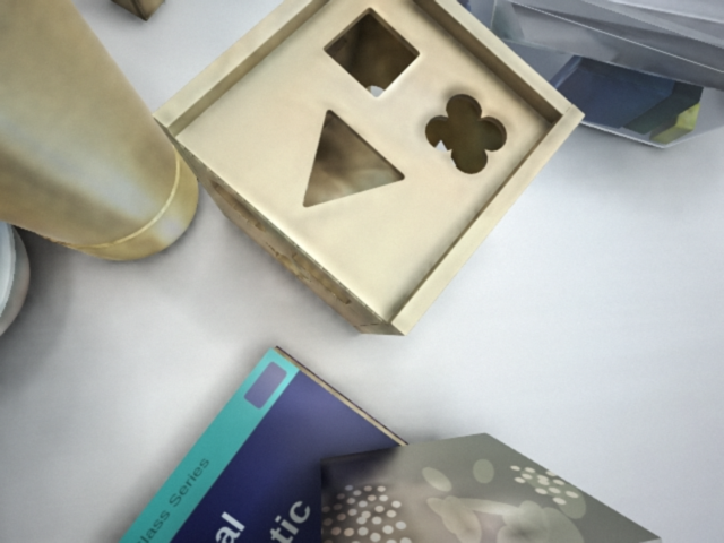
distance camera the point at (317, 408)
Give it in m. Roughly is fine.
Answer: 0.24m
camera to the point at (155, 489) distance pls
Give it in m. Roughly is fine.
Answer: 0.26m
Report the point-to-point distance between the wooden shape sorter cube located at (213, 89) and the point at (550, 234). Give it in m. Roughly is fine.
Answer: 0.28m
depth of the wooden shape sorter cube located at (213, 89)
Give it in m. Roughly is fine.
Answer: 0.16m
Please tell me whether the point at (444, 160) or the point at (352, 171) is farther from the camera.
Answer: the point at (352, 171)
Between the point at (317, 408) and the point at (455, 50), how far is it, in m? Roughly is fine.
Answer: 0.22m
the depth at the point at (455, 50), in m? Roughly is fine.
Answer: 0.19m
